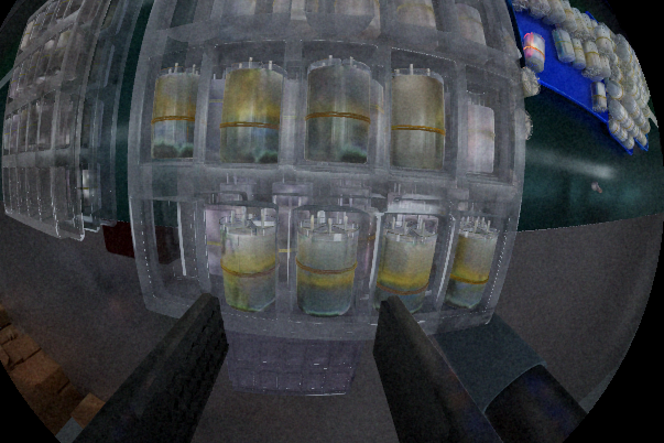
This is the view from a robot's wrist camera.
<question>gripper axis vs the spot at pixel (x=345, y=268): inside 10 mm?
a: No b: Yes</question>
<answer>a: No</answer>
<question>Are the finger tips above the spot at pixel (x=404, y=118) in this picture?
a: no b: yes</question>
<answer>a: no</answer>
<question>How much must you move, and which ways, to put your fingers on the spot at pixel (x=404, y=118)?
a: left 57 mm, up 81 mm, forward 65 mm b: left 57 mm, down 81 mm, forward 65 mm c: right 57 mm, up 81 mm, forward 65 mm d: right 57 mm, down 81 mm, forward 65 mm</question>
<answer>c: right 57 mm, up 81 mm, forward 65 mm</answer>
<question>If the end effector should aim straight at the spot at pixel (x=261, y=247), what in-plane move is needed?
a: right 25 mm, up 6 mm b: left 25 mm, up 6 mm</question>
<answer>b: left 25 mm, up 6 mm</answer>
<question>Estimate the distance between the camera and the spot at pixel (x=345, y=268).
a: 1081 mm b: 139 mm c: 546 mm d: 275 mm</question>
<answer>b: 139 mm</answer>
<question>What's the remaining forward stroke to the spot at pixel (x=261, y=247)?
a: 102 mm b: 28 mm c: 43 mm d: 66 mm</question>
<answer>d: 66 mm</answer>
